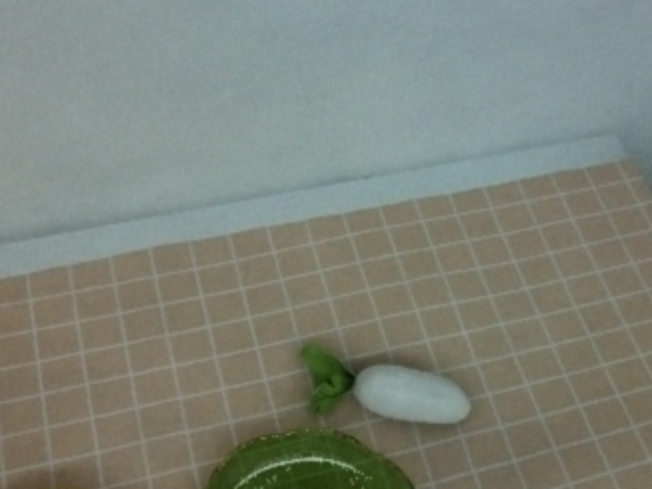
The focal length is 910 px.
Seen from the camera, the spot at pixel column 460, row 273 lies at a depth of 113.2 centimetres.
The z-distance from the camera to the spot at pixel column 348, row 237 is 114.4 centimetres.
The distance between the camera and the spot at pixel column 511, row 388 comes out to 105.7 centimetres.
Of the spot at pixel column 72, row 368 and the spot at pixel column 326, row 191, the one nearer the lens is the spot at pixel column 72, row 368.
